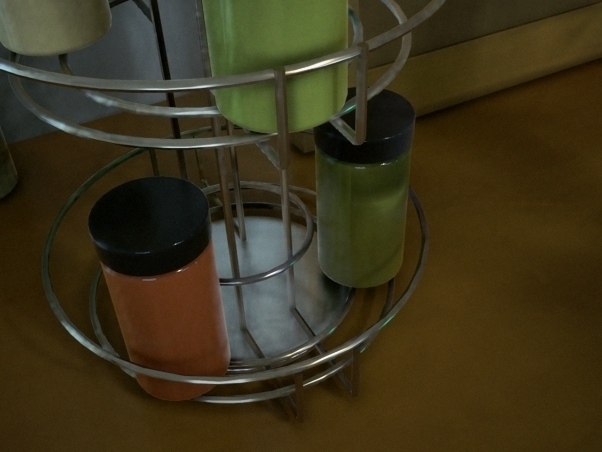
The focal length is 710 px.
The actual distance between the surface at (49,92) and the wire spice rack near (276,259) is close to 212 millimetres.
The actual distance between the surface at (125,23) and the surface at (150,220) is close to 259 millimetres.
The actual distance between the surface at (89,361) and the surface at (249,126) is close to 171 millimetres.
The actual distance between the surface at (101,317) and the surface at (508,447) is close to 199 millimetres.
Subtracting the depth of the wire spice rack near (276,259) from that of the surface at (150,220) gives -117 millimetres.
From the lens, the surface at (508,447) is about 291 millimetres away.
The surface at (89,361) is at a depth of 333 millimetres.
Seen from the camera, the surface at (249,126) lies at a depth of 216 millimetres.
